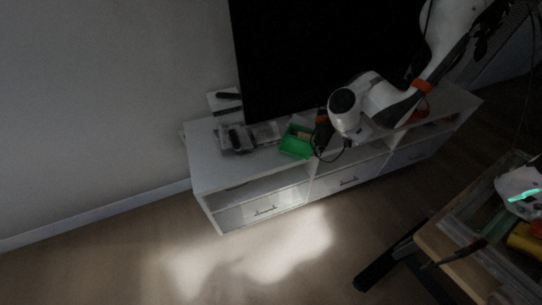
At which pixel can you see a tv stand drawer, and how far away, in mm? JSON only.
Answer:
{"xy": [239, 218], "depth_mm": 1101}

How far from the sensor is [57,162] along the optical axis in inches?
37.95

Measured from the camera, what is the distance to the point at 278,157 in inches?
35.52

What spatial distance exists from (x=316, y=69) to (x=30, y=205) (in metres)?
1.636

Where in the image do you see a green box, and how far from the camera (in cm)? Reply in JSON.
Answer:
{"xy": [296, 144], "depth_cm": 89.3}

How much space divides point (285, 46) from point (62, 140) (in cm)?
106.4

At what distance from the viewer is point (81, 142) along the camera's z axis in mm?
944

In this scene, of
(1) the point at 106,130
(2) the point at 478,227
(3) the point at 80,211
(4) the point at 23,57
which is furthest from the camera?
(3) the point at 80,211

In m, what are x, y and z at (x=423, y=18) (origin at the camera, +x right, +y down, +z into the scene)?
(0.357, -0.314, 0.469)

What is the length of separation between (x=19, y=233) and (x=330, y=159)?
1.861 metres

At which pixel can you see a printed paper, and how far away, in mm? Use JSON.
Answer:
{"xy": [263, 132], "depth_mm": 969}

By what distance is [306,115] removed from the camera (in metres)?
1.084

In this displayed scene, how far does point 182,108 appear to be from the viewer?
1019 millimetres

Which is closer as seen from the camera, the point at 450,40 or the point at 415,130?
the point at 450,40

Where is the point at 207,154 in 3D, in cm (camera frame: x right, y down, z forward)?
(-28.8, 1.0, 91.6)

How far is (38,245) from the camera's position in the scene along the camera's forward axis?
49.23 inches

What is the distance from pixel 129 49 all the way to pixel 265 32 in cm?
52.4

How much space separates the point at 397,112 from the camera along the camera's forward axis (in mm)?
496

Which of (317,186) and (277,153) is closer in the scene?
(277,153)

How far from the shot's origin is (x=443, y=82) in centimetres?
127.6
